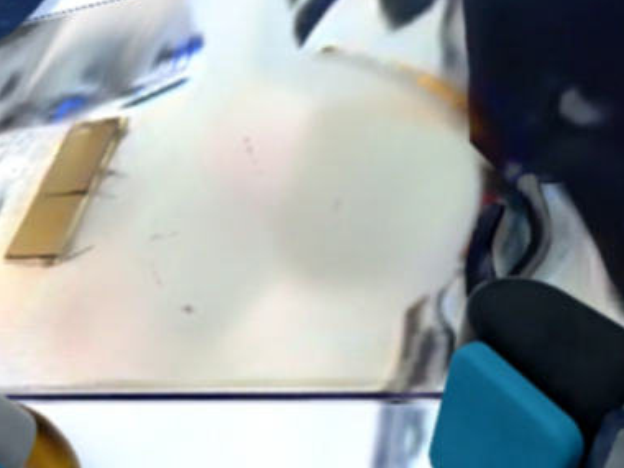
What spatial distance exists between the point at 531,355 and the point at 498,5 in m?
0.176

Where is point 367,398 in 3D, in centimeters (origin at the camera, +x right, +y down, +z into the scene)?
(1.2, 3.7, 20.4)

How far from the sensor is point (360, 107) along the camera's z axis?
0.266 meters

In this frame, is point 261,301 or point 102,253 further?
point 102,253

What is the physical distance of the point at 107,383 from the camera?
9.24 inches

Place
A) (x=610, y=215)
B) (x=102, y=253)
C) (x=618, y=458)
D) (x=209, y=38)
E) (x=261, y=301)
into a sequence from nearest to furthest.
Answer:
(x=618, y=458) < (x=610, y=215) < (x=261, y=301) < (x=102, y=253) < (x=209, y=38)

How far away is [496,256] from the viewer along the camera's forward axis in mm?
215

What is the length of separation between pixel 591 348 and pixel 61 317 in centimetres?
18.3

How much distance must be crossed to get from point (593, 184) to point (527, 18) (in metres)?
0.061

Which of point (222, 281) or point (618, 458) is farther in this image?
point (222, 281)

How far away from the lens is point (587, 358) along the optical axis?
4.13 inches

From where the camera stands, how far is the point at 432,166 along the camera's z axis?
240 mm

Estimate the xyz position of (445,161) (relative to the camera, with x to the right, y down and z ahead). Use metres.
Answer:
(0.035, -0.019, 0.240)

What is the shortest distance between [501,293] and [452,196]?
12.0 cm

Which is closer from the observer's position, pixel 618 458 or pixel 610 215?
pixel 618 458

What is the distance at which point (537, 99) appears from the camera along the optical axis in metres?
0.236

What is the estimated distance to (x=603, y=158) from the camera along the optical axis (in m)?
0.217

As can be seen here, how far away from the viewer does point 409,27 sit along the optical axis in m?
0.280

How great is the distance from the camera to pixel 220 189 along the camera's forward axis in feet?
0.872

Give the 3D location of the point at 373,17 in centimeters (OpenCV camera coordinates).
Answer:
(1.9, -6.9, 29.0)

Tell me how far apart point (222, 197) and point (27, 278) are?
0.066 meters

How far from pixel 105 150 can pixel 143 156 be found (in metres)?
0.014

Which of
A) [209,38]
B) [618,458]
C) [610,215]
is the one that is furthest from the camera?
[209,38]
